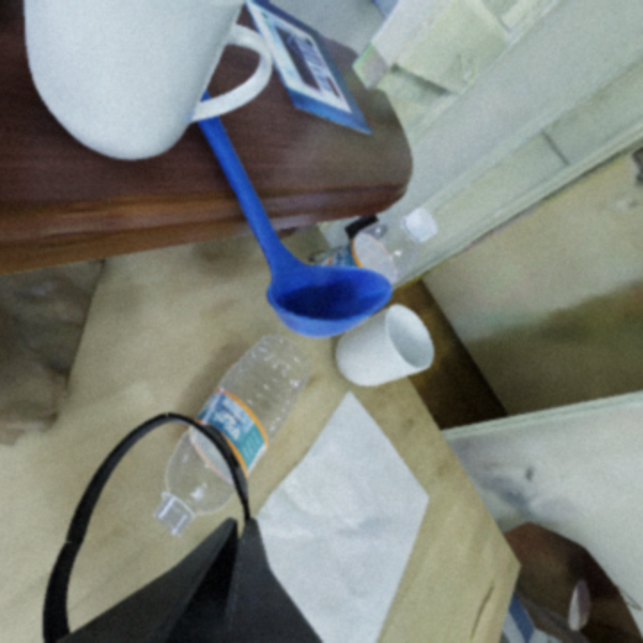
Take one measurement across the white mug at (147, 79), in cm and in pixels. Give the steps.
True span ≈ 12.2 cm
Edges: (34, 79), (269, 79)
Apparent span = 269 - 34 = 235 px
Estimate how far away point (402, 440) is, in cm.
46.5
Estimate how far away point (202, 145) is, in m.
0.244
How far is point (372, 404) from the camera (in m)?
0.461
